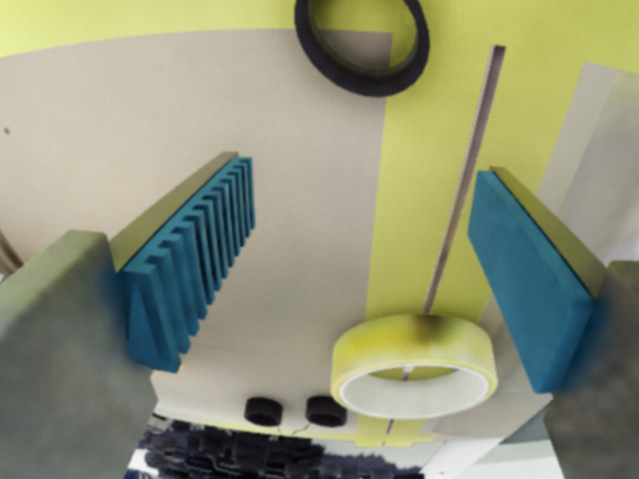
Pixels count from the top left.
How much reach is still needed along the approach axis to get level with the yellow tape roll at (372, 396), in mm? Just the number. 82
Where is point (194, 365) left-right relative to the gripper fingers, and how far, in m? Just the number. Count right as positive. -0.116
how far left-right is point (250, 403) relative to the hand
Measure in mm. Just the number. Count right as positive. -89
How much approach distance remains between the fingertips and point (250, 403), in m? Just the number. 0.109
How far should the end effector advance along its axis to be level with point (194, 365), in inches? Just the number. 3.9
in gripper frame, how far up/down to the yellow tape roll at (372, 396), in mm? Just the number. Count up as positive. -159
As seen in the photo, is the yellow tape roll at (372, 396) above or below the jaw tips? below
